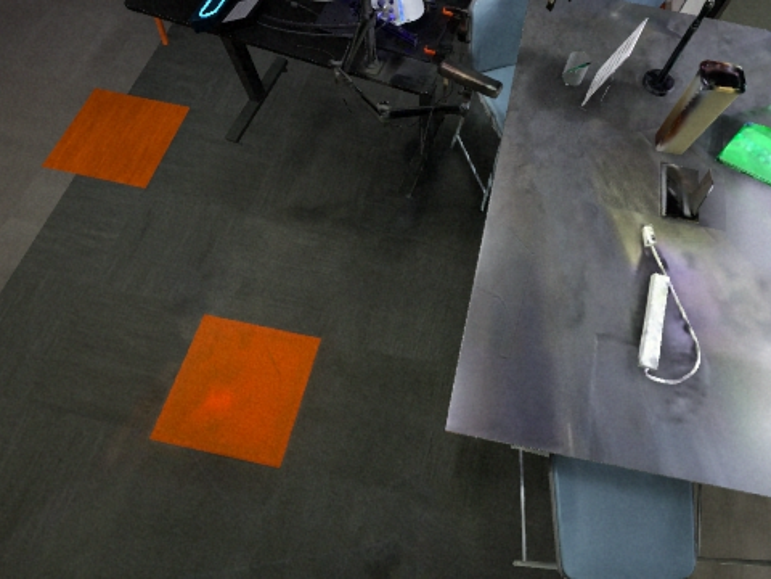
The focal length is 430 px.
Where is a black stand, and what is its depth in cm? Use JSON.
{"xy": [654, 81], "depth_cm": 160.7}
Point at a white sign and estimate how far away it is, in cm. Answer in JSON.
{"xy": [604, 78], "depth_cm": 143.8}
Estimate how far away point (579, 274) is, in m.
1.32
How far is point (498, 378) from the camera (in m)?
1.19
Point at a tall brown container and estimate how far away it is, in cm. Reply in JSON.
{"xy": [693, 121], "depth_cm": 136.0}
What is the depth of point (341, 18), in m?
1.61
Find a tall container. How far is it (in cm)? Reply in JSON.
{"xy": [715, 74], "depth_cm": 125.8}
